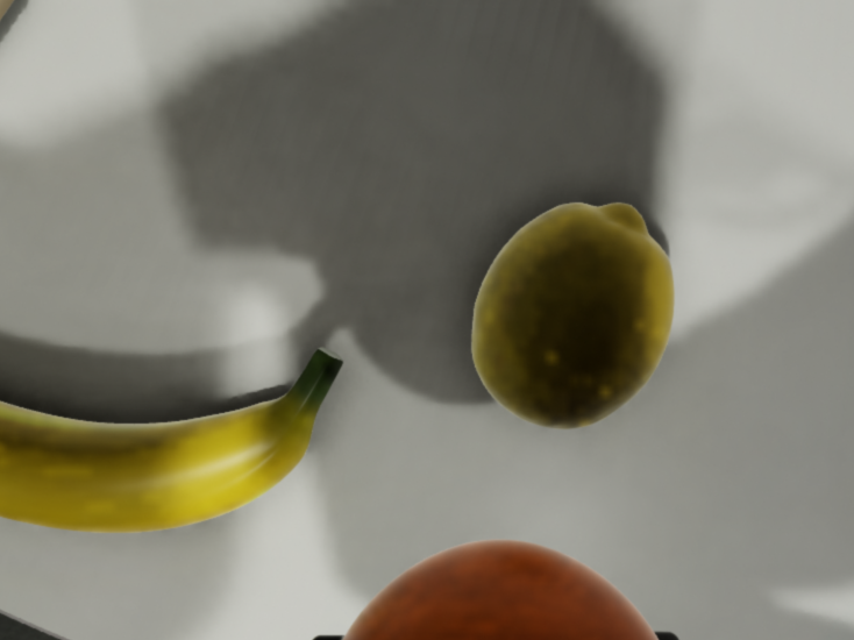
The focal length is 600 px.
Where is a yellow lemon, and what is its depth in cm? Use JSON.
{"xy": [543, 319], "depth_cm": 14.1}
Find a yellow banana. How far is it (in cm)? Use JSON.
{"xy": [176, 467], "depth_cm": 18.1}
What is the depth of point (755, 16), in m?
0.16
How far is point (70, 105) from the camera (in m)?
0.18
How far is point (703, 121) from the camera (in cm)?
17.3
